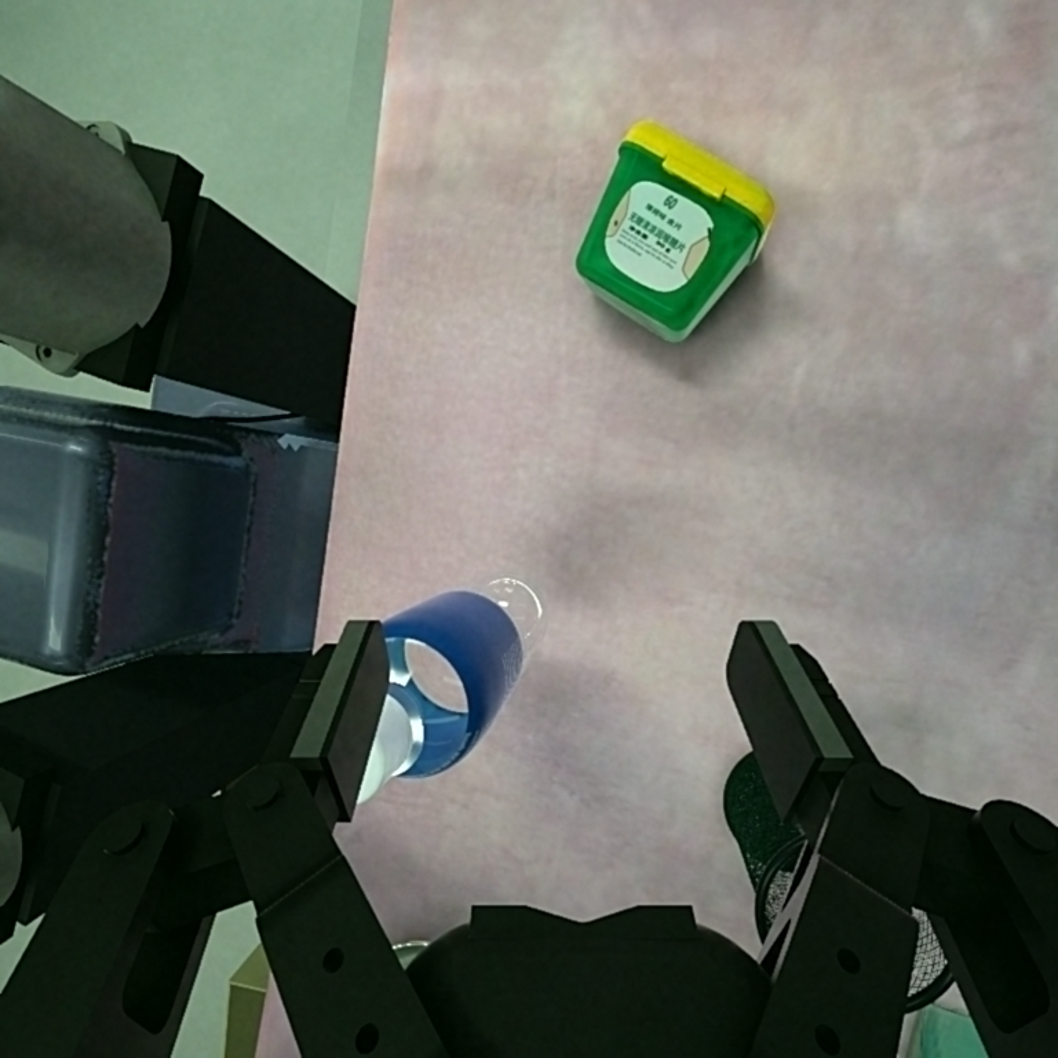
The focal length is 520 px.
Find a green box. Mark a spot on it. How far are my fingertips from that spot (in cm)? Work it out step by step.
Where the fingertips would meet: pixel (558, 629), depth: about 13.3 cm
Green box: pixel (650, 236), depth: about 27.2 cm
Forward = object depth - fingertip depth = 27.2 - 13.3 = 13.9 cm
Right of the fingertips: about 5.7 cm
Down from the fingertips: about -17.9 cm
Straight-line distance = sqrt(forward^2 + right^2 + down^2) = sqrt(13.9^2 + 5.7^2 + (-17.9)^2) = 23.4 cm
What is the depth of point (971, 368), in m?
0.302
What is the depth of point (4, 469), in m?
0.400
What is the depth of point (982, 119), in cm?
29.5
